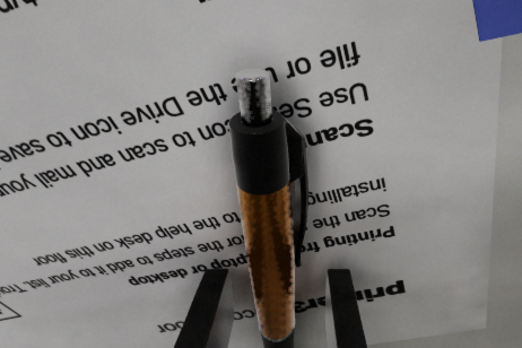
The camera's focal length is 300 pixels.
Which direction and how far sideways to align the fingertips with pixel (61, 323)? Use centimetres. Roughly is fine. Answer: Left by 8 cm
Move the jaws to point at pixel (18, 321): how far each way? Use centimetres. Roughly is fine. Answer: Left by 10 cm; down by 2 cm
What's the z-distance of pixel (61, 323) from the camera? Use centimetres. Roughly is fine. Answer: 11 cm
